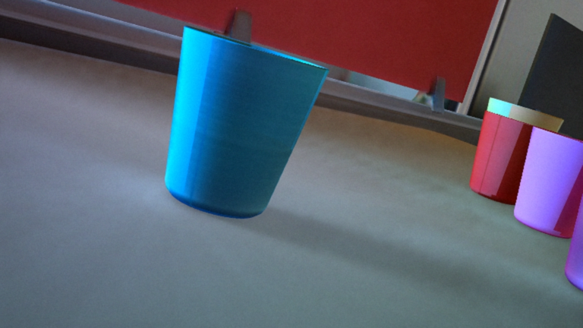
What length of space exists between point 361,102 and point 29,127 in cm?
92.0

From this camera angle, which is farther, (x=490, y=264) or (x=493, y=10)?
(x=493, y=10)

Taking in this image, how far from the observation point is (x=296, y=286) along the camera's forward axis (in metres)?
0.252

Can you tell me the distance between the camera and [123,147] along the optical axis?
39.1cm

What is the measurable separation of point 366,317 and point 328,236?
9.6 cm

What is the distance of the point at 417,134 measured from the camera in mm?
1185

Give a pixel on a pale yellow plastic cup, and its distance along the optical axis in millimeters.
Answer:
(534, 117), 607 millimeters

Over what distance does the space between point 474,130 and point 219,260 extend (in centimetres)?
139.7

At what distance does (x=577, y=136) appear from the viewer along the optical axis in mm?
2097

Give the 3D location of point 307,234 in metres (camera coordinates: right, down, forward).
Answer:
(0.008, 0.037, 0.327)

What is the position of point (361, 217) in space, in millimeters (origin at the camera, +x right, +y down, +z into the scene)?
(45, 34, 399)

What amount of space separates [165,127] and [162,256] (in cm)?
26.6

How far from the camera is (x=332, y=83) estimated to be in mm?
1178

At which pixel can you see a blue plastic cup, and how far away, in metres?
(222, 143), 0.293 metres

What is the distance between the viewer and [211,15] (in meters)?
0.981

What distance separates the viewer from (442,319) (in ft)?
0.870

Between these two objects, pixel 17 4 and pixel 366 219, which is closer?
pixel 366 219

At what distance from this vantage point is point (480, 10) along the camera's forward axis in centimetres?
146.4

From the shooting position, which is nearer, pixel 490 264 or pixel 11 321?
pixel 11 321
